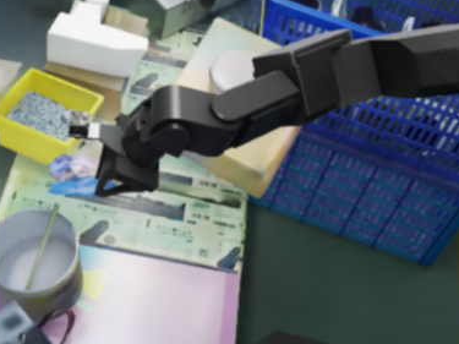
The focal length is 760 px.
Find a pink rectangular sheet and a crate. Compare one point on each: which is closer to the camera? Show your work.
Pink rectangular sheet: pixel (167, 325), depth ≈ 110.6 cm
Crate: pixel (380, 198), depth ≈ 206.9 cm
Comparison: 110.6 < 206.9
Closer: pink rectangular sheet
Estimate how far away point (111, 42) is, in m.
1.255
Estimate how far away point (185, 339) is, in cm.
109.5
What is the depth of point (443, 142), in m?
1.859
